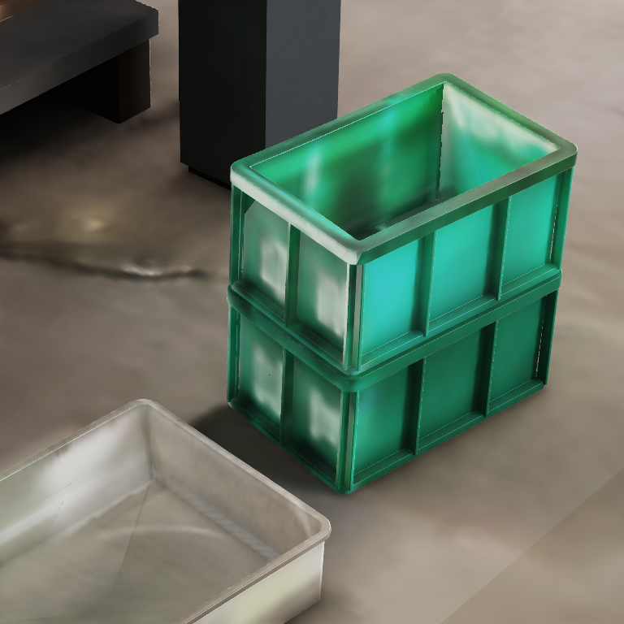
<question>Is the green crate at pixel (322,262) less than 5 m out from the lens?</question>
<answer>Yes.</answer>
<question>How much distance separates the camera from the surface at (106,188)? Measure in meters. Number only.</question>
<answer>2.74</answer>
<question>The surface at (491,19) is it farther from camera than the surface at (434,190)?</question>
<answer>Yes.</answer>
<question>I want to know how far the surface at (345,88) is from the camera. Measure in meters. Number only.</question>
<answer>2.96</answer>
